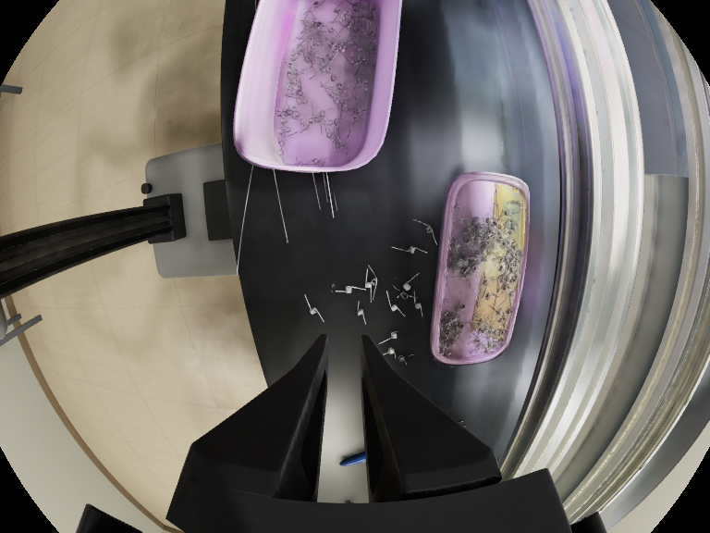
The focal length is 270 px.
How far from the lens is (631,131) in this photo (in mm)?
60

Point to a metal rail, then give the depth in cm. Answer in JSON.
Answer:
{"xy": [585, 85], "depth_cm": 5.5}

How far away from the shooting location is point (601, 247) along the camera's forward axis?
0.249 ft

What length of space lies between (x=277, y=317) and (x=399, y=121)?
0.16 meters

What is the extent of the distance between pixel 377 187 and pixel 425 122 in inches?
2.13

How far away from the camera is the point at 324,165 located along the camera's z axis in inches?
6.21

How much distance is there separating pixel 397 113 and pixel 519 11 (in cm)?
16.0

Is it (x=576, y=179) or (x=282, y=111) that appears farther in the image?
(x=282, y=111)

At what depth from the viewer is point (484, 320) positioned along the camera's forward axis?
0.629ft

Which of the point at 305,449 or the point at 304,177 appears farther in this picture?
the point at 304,177

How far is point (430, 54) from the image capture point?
0.465 ft

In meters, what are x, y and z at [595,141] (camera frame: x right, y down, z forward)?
(0.081, -0.042, 0.060)

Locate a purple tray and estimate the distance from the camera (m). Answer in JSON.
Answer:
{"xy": [489, 253], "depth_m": 0.173}

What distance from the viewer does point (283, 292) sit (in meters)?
0.18

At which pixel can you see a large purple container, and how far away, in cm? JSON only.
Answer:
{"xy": [280, 95], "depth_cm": 14.4}

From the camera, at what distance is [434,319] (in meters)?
0.18

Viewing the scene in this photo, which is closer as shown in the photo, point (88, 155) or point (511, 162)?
point (511, 162)

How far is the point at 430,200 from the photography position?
169 millimetres

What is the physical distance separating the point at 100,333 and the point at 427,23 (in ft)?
6.61

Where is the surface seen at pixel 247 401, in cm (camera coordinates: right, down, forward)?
(-57.4, 71.7, 126.4)
